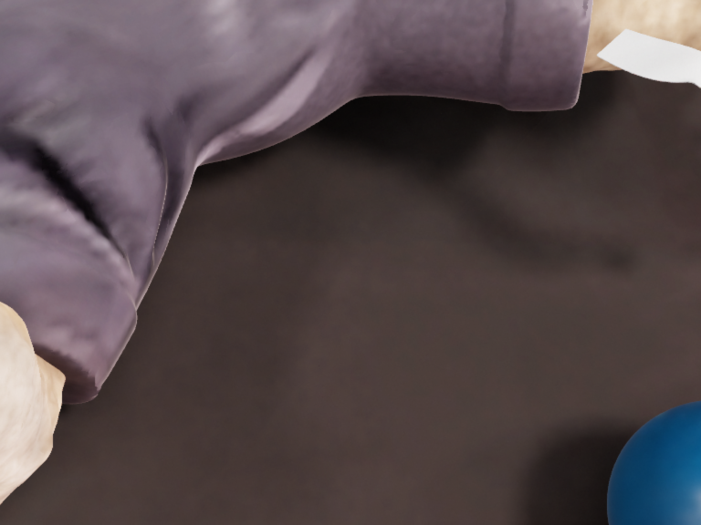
Give me the range from the camera to the spot at pixel (650, 464).
=> 23.8 cm.
How far from the camera would you say the spot at pixel (314, 231) is?
=> I'd say 29.9 cm.
How far would I have to move to get from the spot at pixel (7, 103) to the spot at pixel (53, 354) in a straight line?
=> roughly 6.3 cm
Distance of the spot at pixel (3, 370) from the lens?
=> Depth: 17.8 cm.
For this image, is the spot at pixel (612, 452) less than 14 cm away from the camera? Reply YES or NO.
=> NO
